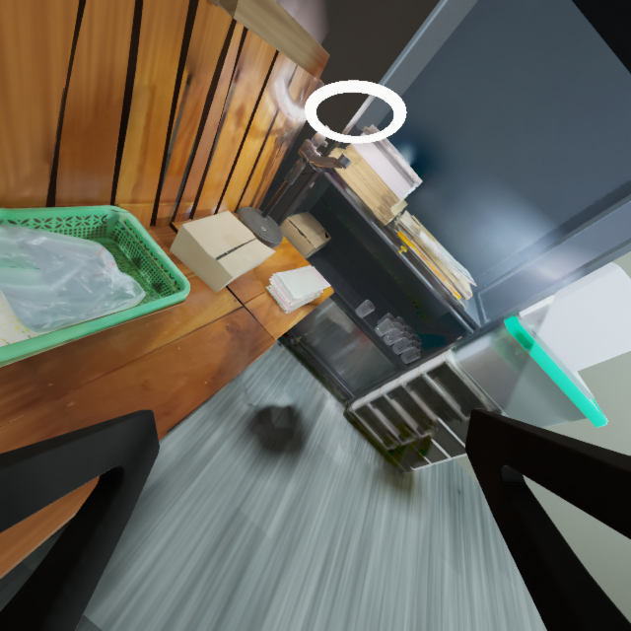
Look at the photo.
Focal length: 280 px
lens-to-cabinet at <434, 293> distance: 97.2 cm.
distance camera to the black lamp stand at <265, 226>: 96.9 cm.
more remote of the point at <527, 370> and the point at <303, 334>: The point at <303, 334>.
